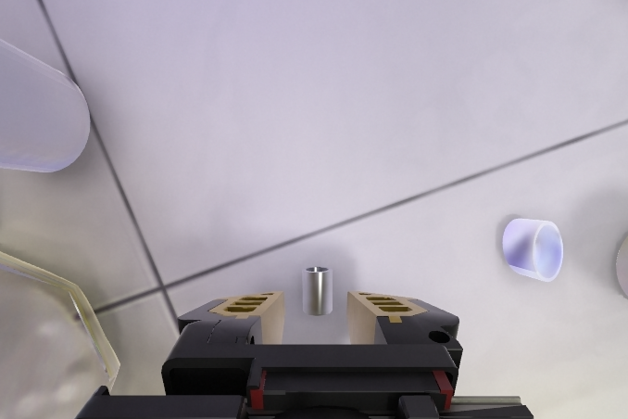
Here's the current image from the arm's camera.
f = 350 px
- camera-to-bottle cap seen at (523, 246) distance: 7.0 in
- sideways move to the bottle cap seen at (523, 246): 4.2 in to the right
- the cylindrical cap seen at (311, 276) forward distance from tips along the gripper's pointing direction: 0.5 in
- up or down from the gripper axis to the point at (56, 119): Up
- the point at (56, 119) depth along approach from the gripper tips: 0.6 in
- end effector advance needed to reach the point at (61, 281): 0.8 in
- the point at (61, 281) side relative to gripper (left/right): Left
